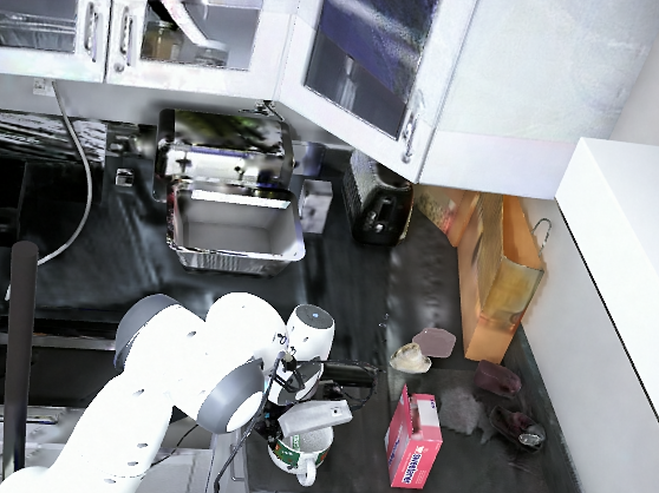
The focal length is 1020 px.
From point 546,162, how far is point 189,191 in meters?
0.91

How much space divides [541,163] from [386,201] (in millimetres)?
565

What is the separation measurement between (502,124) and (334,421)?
26.51 inches

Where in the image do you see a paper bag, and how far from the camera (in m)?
(497,267), 2.268 m

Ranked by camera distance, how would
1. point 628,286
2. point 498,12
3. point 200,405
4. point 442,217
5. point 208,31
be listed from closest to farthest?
point 628,286
point 200,405
point 498,12
point 208,31
point 442,217

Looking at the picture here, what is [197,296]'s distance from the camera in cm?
236.5

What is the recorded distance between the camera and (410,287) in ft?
8.38

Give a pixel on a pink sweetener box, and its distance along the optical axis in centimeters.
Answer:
[405, 445], 198.4 centimeters

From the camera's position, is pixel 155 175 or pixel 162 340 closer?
pixel 162 340

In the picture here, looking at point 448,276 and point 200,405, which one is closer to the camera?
point 200,405

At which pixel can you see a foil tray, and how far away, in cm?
[220, 237], 254.3 cm

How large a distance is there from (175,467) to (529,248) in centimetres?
111.1

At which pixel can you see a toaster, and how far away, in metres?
(249,152), 2.533 metres

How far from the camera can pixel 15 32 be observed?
2.03 metres

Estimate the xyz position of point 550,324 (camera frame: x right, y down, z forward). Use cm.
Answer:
(48.7, 17.3, 224.0)

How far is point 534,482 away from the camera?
7.037ft

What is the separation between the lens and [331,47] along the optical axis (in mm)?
2078

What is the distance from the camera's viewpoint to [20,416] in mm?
1563

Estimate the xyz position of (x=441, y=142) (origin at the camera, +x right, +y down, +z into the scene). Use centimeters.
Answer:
(22.1, -20.7, 202.0)

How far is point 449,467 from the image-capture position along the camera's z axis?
212.8 cm

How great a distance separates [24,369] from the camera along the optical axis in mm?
1500

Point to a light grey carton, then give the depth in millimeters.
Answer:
(314, 210), 2593 millimeters
